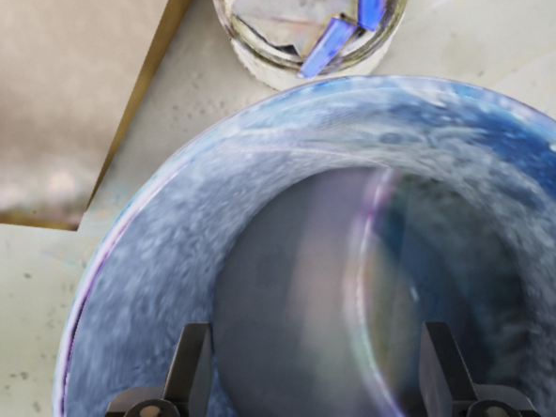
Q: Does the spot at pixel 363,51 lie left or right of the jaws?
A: In this image, the spot at pixel 363,51 sits on the gripper's right.
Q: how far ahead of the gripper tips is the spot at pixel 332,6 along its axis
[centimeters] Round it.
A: For the fingertips to be even with the spot at pixel 332,6, the arm must advance 32 centimeters.
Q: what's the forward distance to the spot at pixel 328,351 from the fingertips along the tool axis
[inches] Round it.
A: Depth-wise, along the approach, the spot at pixel 328,351 lies in front of the fingers by 8 inches.
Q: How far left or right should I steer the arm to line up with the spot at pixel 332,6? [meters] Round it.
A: The horizontal offset in the image from the tool tip to the spot at pixel 332,6 is 0.02 meters to the right.
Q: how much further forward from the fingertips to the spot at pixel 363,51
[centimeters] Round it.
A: To be level with the spot at pixel 363,51, the gripper must still advance 32 centimeters.
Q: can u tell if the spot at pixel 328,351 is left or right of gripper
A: Measured against the claw, the spot at pixel 328,351 lies right.
